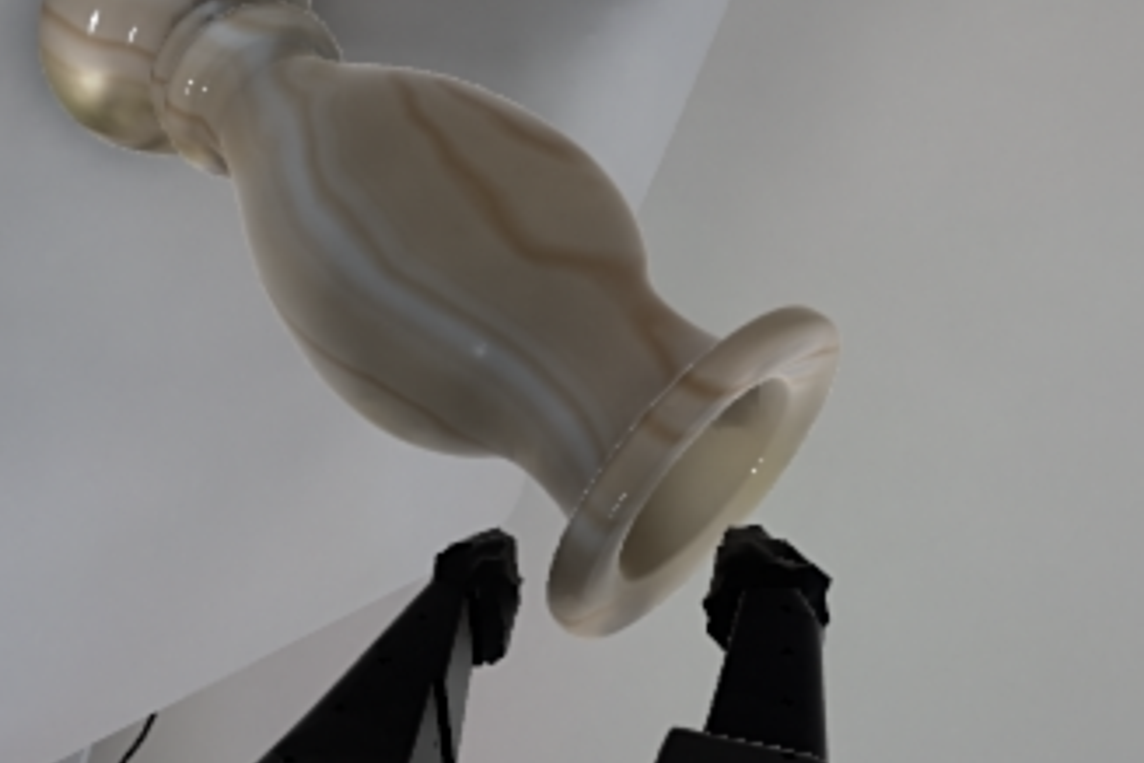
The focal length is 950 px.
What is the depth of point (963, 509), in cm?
72.9
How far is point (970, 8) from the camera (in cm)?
69.6
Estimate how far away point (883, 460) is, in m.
0.764
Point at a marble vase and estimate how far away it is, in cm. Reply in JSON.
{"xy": [204, 19], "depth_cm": 23.0}
